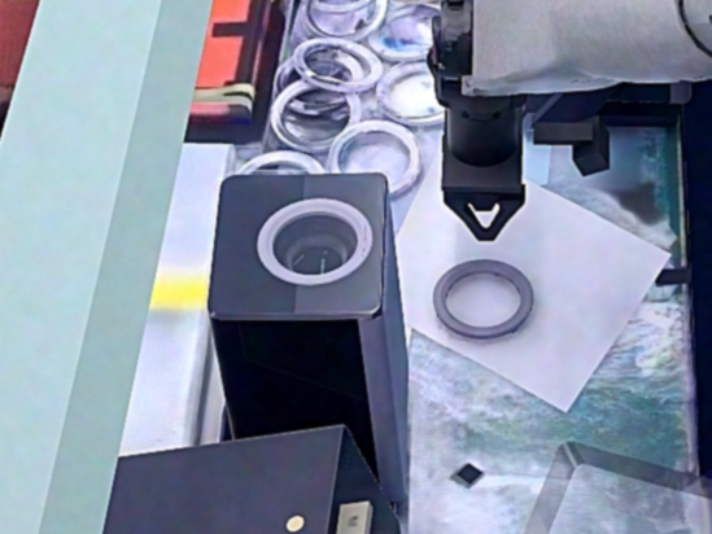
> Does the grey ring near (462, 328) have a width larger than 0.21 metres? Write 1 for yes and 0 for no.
0
